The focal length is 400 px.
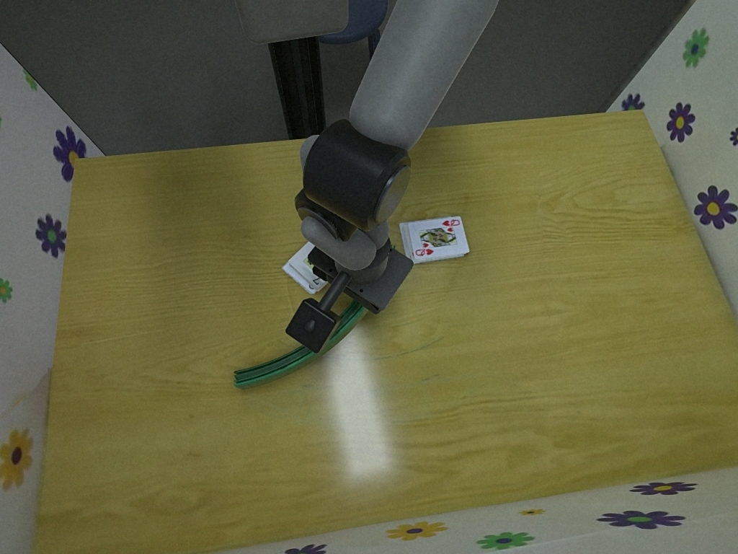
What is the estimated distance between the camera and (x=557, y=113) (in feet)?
5.456

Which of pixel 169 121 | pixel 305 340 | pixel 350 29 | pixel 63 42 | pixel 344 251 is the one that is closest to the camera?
pixel 344 251

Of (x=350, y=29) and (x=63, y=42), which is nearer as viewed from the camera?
(x=350, y=29)

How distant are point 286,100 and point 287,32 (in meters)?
0.285

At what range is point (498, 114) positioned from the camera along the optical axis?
1.648 metres

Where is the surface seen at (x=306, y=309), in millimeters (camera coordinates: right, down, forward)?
(-62, 32, 400)

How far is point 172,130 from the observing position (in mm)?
1551

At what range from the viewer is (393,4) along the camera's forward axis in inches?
72.00

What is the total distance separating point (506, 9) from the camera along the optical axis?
1.852 metres

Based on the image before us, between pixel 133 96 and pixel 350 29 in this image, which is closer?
pixel 350 29

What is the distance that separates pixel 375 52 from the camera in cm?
26.7

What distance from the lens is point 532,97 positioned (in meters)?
1.685

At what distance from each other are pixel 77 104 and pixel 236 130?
2.073 ft

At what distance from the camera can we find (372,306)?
440 millimetres

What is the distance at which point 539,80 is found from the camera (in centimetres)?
171.8

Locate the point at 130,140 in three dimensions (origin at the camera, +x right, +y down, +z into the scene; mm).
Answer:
(-911, -521, 1527)

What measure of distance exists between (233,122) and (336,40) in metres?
0.619

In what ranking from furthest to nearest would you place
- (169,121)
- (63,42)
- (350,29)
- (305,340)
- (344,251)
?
1. (63,42)
2. (169,121)
3. (350,29)
4. (305,340)
5. (344,251)

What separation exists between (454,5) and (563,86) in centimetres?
178.7

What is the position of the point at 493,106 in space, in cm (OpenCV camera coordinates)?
(51.5, -70.7, 166.0)

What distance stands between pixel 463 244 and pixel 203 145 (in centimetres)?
128.6

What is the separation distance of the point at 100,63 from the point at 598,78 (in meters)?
2.099

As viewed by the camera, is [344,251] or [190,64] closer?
[344,251]
